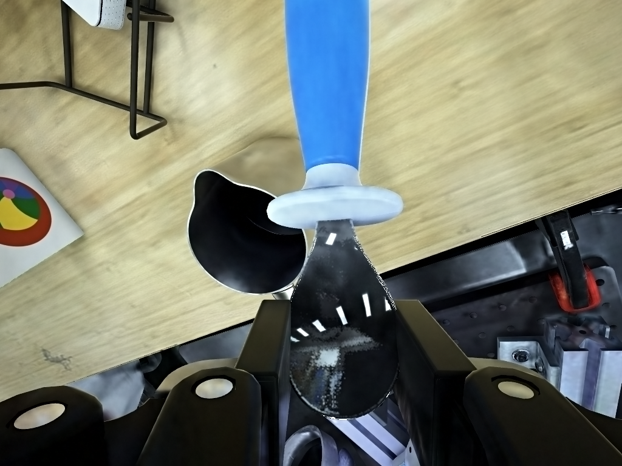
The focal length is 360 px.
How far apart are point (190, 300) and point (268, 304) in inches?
10.99

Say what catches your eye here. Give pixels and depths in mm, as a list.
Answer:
- black wire rack (151, 18): 202 mm

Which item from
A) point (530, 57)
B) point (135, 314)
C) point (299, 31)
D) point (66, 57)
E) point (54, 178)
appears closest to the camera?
point (299, 31)

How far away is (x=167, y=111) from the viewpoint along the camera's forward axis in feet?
0.853

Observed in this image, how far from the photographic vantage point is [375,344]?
85mm

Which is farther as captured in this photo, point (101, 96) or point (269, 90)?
point (101, 96)

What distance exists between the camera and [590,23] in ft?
0.643

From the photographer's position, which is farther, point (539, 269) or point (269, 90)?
point (539, 269)

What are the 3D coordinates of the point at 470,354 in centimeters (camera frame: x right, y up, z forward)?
(15.5, -11.8, 35.3)

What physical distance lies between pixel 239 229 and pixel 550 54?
22.2 cm

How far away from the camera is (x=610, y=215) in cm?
28.5

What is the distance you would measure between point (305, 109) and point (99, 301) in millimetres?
360

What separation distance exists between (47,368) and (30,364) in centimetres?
2.4

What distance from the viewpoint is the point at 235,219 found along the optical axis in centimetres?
27.0

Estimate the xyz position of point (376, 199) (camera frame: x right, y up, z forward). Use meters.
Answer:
(0.014, 0.007, 0.077)

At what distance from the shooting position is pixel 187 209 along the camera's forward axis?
29.5 cm

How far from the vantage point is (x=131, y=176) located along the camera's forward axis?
29.0 cm

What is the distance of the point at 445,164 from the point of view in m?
0.243
